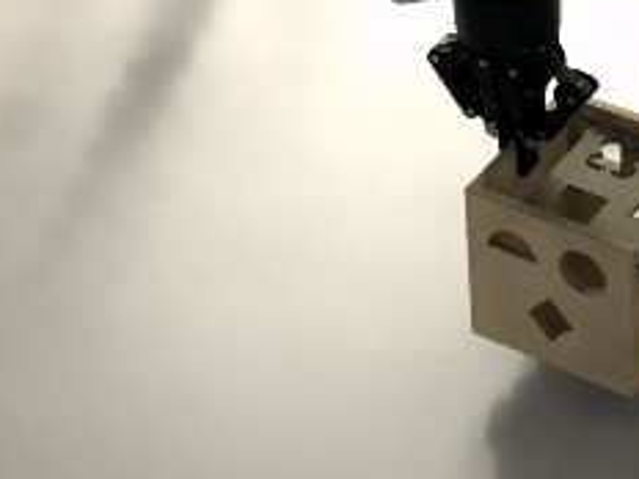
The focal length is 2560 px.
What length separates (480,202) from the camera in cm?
181.6

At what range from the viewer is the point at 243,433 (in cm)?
190.8

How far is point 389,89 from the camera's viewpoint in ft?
7.291

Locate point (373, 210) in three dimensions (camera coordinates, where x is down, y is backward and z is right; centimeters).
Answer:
(-2.4, -209.5, 4.4)

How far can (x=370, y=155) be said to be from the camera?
2153mm

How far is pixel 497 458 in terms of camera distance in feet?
6.097

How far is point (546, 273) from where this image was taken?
181.9cm

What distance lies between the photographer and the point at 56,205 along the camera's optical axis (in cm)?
214.6

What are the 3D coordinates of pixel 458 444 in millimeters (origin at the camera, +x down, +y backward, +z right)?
(150, -1874, 101)

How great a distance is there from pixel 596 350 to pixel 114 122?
57.2 cm

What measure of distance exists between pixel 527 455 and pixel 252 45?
23.17 inches

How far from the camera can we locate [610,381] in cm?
184.7

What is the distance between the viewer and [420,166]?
84.00 inches

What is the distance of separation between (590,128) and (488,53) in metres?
0.132

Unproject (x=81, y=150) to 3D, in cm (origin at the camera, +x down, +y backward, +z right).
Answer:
(-7.7, -220.2, -20.4)
